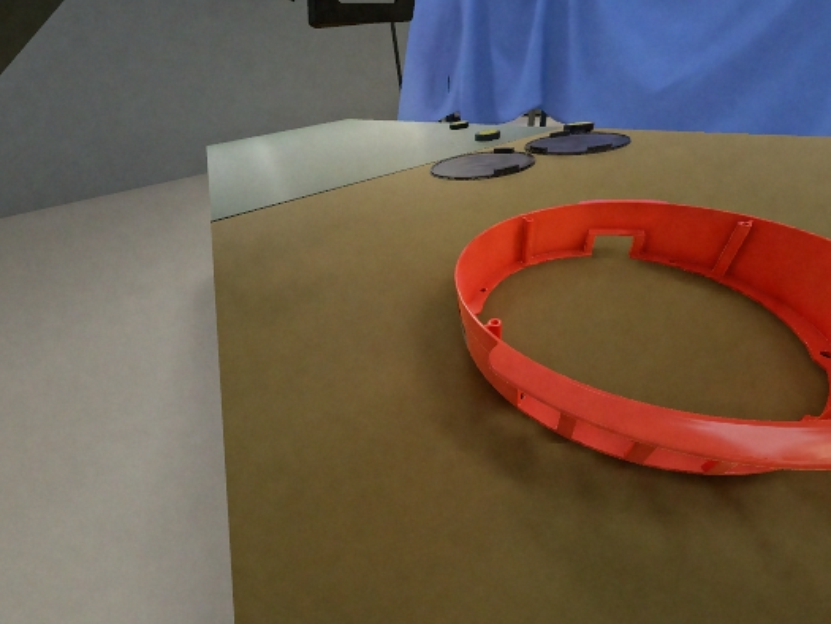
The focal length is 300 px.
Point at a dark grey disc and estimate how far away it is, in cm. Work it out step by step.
Location: (611, 140)
Endpoints: (530, 142), (631, 142)
Span in pixels = 631 - 530 = 101 px
Actual span ~ 20.8 cm
Distance from the camera = focal length * actual span / span in pixels = 300 * 20.8 / 101 = 61.8 cm
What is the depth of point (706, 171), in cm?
41.7
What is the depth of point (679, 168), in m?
0.441
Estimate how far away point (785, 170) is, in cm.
38.7
